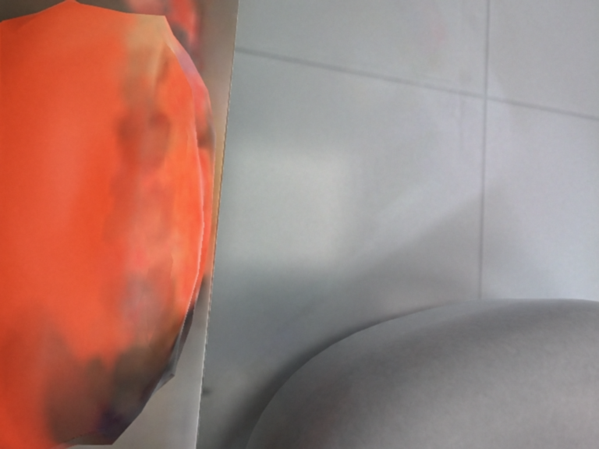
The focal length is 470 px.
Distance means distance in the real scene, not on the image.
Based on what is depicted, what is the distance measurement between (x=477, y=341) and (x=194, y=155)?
29.6 centimetres

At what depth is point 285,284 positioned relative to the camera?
59.8 cm

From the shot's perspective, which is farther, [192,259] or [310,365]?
[310,365]

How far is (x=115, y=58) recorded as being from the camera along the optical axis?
0.843 feet

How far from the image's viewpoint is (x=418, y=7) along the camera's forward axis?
2.252 ft

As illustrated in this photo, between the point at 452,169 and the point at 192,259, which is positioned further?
the point at 452,169

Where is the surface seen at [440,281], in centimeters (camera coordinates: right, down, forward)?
(19.7, 7.9, 65.5)

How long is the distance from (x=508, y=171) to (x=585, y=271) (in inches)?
7.85

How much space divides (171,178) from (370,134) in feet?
1.428

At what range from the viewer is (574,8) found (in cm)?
76.2

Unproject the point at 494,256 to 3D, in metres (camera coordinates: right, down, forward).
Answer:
(0.284, 0.046, 0.681)

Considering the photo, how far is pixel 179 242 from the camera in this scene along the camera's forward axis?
10.40 inches

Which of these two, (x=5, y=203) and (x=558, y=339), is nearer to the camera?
(x=5, y=203)

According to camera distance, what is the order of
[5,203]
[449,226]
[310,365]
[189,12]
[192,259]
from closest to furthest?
1. [5,203]
2. [192,259]
3. [189,12]
4. [310,365]
5. [449,226]

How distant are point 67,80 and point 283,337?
1.380 ft

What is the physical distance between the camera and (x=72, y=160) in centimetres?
24.6

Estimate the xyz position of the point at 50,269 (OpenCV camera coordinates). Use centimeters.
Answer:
(-12.6, 2.3, 23.7)

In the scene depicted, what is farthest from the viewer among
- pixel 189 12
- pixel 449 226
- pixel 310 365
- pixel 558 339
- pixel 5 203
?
pixel 449 226

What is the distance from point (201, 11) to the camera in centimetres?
36.6

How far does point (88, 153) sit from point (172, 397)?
7.26 inches

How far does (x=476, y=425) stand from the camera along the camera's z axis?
1.197 ft

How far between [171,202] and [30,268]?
3.03 inches

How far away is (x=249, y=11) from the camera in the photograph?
0.619 meters
